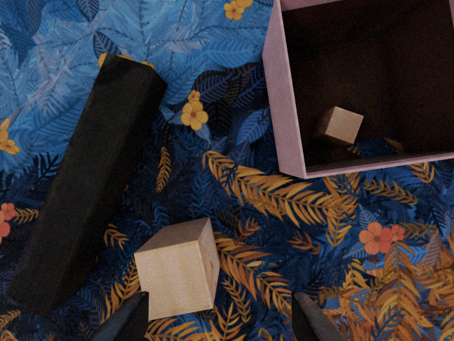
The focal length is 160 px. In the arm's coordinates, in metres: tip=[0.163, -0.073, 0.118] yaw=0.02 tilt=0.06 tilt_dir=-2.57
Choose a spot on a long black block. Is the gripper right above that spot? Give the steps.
Long black block: pixel (122, 131)
Where the gripper would land: (229, 228)
Gap right in the image ≈ -0.106 m
Gap up in the image ≈ 0.110 m
Image right, in the arm's axes = (cos(yaw), sin(yaw)) = (cos(0.02), sin(0.02)) = (1.000, 0.020)
Image up, in the arm's axes = (-sin(yaw), cos(yaw)) = (-0.020, 1.000)
Move = gap right × image right + gap up × image up = -0.106 × (1.000, 0.020) + 0.110 × (-0.020, 1.000) = (-0.108, 0.108) m
Target = tip + move = (0.163, -0.073) + (-0.108, 0.108) = (0.055, 0.035) m
Distance to move = √((-0.108)² + 0.108²) = 0.153 m
Lined up (within 0.02 m)? 0.153 ≥ 0.02, so no
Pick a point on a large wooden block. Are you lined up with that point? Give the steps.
Large wooden block: pixel (182, 281)
Where the gripper would land: (229, 228)
Gap right in the image ≈ -0.037 m
Gap up in the image ≈ -0.023 m
Image right, in the arm's axes = (cos(yaw), sin(yaw)) = (cos(0.02), sin(0.02)) = (1.000, 0.020)
Image up, in the arm's axes = (-sin(yaw), cos(yaw)) = (-0.020, 1.000)
Move = gap right × image right + gap up × image up = -0.037 × (1.000, 0.020) + (-0.023) × (-0.020, 1.000) = (-0.037, -0.024) m
Target = tip + move = (0.163, -0.073) + (-0.037, -0.024) = (0.126, -0.097) m
Distance to move = √((-0.037)² + (-0.024)²) = 0.044 m
Lined up (within 0.02 m)? 0.044 ≥ 0.02, so no
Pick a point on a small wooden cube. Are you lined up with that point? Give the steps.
Small wooden cube: pixel (329, 129)
Where the gripper would land: (229, 228)
Gap right in the image ≈ 0.101 m
Gap up in the image ≈ 0.114 m
Image right, in the arm's axes = (cos(yaw), sin(yaw)) = (cos(0.02), sin(0.02)) = (1.000, 0.020)
Image up, in the arm's axes = (-sin(yaw), cos(yaw)) = (-0.020, 1.000)
Move = gap right × image right + gap up × image up = 0.101 × (1.000, 0.020) + 0.114 × (-0.020, 1.000) = (0.099, 0.116) m
Target = tip + move = (0.163, -0.073) + (0.099, 0.116) = (0.262, 0.043) m
Distance to move = √(0.099² + 0.116²) = 0.153 m
Lined up (within 0.02 m)? 0.153 ≥ 0.02, so no
